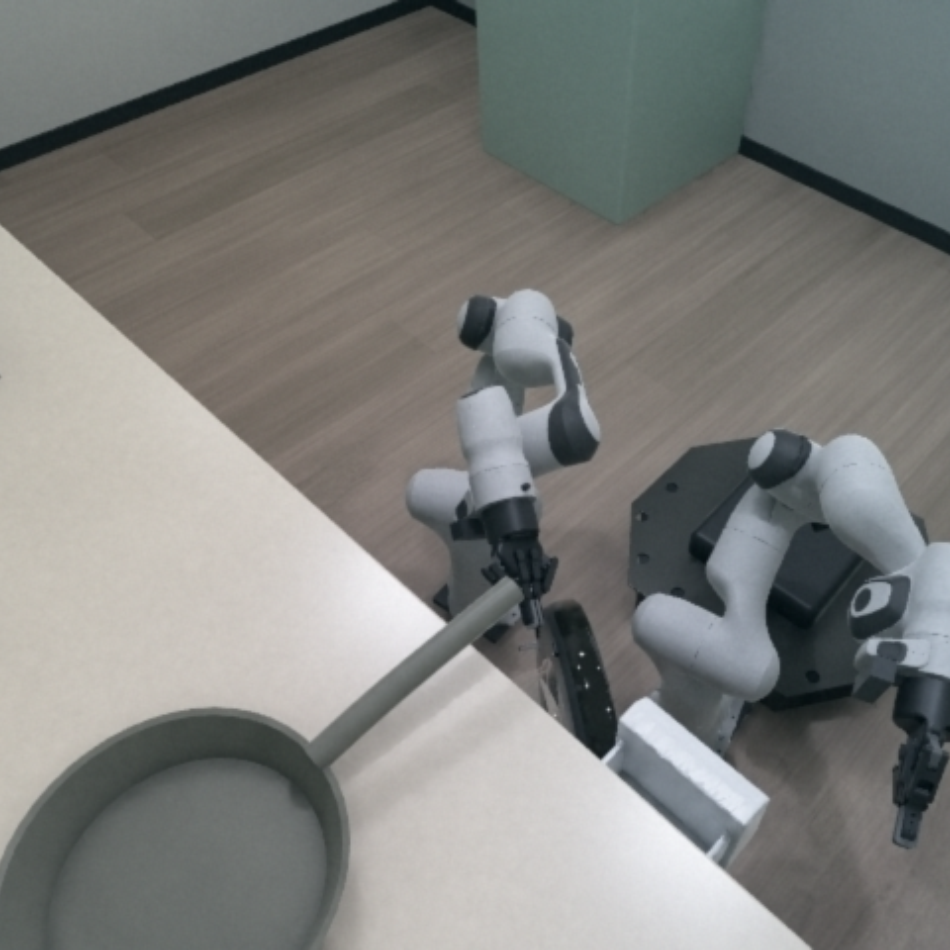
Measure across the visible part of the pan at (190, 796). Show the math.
Real size ~ 20.4 cm
Edges: (228, 708), (321, 941)
Size in pixels = sqrt((321 - 228)**2 + (941 - 708)**2) = 251 px
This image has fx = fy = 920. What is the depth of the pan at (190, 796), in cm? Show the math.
Distance = focal length * real size / size in pixels = 920 * 20.4 / 251 = 74.8 cm
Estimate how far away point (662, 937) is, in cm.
70.8
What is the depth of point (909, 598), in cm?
108.1
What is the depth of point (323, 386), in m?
2.39
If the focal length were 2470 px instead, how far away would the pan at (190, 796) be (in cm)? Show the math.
Distance = focal length * real size / size in pixels = 2470 * 20.4 / 251 = 200.7 cm
